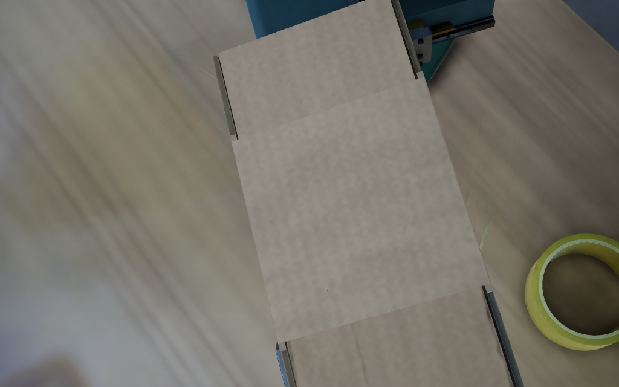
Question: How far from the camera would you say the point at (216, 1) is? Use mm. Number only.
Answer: 780

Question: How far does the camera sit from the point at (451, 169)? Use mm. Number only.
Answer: 334

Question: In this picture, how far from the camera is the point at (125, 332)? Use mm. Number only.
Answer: 690

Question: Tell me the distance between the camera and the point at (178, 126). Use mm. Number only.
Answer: 744

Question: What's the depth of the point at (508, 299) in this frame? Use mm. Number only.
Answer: 658

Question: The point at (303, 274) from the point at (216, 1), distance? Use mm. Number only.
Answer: 507

